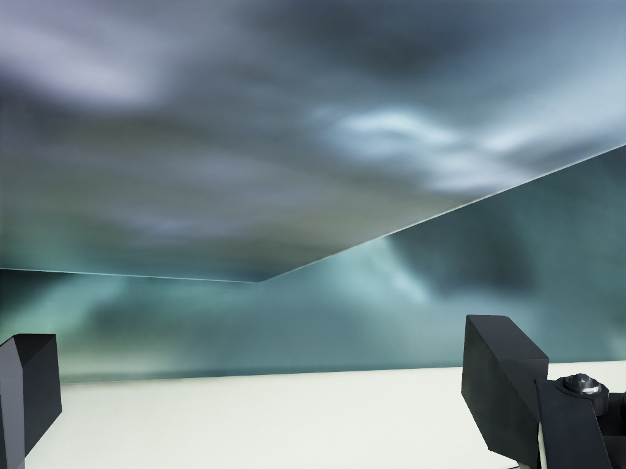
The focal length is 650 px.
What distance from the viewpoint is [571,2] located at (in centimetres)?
7.6

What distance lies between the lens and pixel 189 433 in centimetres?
17.4

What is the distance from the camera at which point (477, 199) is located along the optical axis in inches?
5.78

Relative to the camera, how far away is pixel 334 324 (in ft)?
0.767

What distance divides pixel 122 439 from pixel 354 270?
115 millimetres

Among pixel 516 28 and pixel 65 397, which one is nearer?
pixel 516 28

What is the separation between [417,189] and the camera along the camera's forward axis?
13.3 cm

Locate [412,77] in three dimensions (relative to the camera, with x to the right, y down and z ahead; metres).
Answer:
(0.013, -0.021, 0.088)

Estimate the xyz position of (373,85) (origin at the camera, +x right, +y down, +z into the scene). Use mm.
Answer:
(8, -20, 88)

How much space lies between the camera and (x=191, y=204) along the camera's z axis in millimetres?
124

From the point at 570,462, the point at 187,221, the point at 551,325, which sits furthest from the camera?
the point at 551,325

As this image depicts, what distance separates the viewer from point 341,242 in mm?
166

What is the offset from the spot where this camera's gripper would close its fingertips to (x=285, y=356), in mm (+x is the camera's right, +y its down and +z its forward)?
(0, 17, 99)

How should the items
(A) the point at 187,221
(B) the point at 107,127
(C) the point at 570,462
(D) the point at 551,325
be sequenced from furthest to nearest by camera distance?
(D) the point at 551,325, (A) the point at 187,221, (B) the point at 107,127, (C) the point at 570,462

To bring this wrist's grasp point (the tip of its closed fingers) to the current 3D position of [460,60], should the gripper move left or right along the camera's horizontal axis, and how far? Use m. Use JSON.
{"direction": "right", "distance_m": 0.029}

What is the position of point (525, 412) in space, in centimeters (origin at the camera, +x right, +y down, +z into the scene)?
(2.7, 2.2, 8.2)

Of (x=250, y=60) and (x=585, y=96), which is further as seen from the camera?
(x=585, y=96)

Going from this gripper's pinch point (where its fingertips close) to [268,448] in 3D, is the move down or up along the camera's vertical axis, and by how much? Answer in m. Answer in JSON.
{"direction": "down", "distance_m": 0.040}

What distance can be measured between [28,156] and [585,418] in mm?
83

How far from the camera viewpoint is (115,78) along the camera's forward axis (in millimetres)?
78

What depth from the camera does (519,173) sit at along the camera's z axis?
0.132 metres

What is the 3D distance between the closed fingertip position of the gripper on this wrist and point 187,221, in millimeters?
35

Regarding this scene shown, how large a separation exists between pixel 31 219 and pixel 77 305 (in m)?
0.055

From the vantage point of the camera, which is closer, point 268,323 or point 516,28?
point 516,28

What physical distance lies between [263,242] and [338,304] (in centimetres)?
8.8

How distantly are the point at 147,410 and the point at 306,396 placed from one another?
2.22 inches
